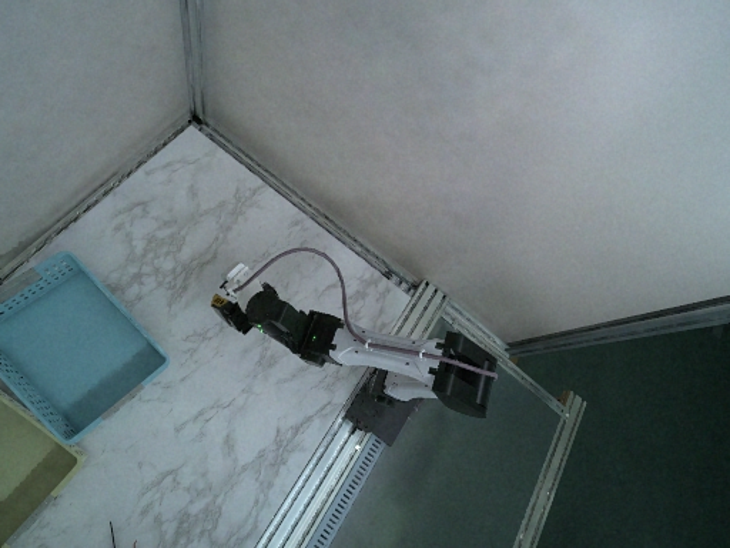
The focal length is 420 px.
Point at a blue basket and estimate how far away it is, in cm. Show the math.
Position in the image: (76, 364)
Endpoints: (6, 282), (122, 407)
Apparent size = √((122 − 6)² + (407 − 282)²) = 171 px
True size ≈ 30.4 cm
Distance from the camera = focal length × true size / apparent size = 420 × 30.4 / 171 = 74.7 cm
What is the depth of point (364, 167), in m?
0.917
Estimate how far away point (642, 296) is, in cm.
76.3
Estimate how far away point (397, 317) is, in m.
1.068
